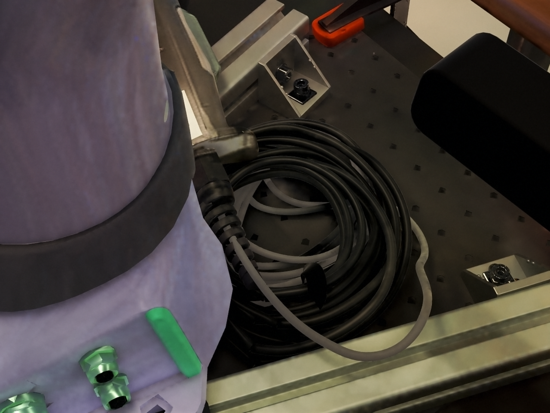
[INFO] the grey cable @ (282, 277) depth (from camera) (cm): 49.7
[INFO] distance from camera to the coiled black cable @ (386, 275) (cm): 47.5
[INFO] closer one (the spot at pixel (451, 7), the spot at pixel (16, 27)): spot at pixel (16, 27)
[INFO] the spot at pixel (179, 13) z distance from camera (cm): 56.2
[INFO] depth reading for the spot at pixel (462, 214) (cm): 54.2
[INFO] the spot at pixel (479, 119) observed depth (cm): 26.6
[INFO] real distance the grey cable @ (282, 277) to the coiled black cable @ (386, 275) (cm): 6.6
